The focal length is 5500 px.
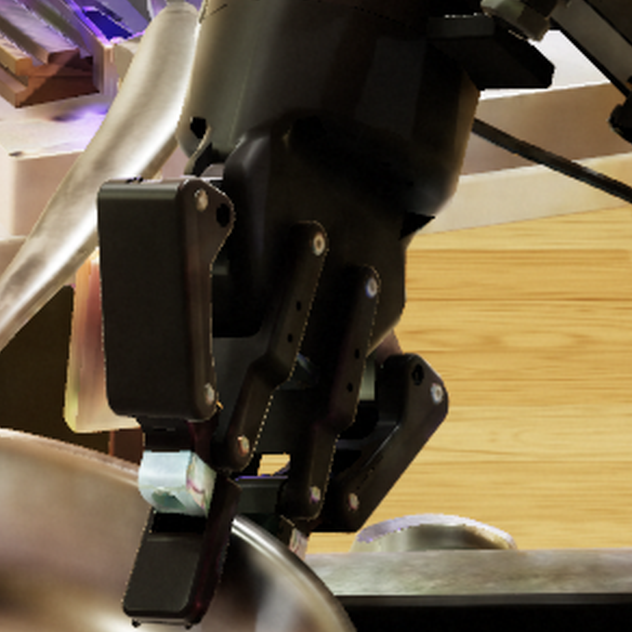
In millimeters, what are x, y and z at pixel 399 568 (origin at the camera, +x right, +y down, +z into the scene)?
(23, 70, 1531)

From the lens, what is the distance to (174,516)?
1378mm

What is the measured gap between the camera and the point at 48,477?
1404 millimetres

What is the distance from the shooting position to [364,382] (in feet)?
4.71

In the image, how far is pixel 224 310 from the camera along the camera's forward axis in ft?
4.53

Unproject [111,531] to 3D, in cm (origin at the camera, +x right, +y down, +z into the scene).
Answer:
(-5.2, 5.5, 139.6)

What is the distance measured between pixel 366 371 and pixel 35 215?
1.619ft

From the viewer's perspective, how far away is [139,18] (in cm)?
201.5

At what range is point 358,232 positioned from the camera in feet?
4.64

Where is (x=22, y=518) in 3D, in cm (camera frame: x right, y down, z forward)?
(-7.5, 5.2, 140.8)

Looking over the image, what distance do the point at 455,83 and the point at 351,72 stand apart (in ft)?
0.10

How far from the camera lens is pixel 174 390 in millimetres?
1353

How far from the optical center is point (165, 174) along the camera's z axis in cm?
192.7

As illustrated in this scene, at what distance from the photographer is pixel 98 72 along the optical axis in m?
1.94
